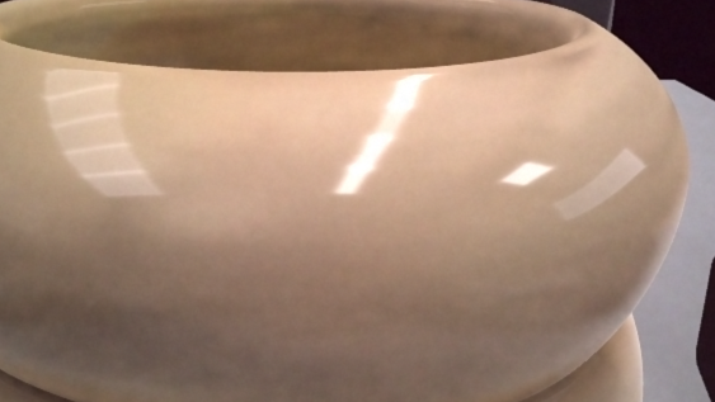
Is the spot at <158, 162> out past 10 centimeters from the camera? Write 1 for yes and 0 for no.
0

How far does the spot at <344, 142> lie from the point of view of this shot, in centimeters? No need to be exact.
The spot at <344, 142> sits about 7 centimeters away.

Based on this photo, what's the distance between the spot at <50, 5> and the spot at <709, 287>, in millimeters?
roughly 96 millimeters

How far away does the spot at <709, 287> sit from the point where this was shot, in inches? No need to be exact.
I'd estimate 4 inches.

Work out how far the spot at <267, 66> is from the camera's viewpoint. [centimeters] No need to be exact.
Maybe 15 centimeters.

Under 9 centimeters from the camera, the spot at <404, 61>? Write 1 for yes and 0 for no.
0

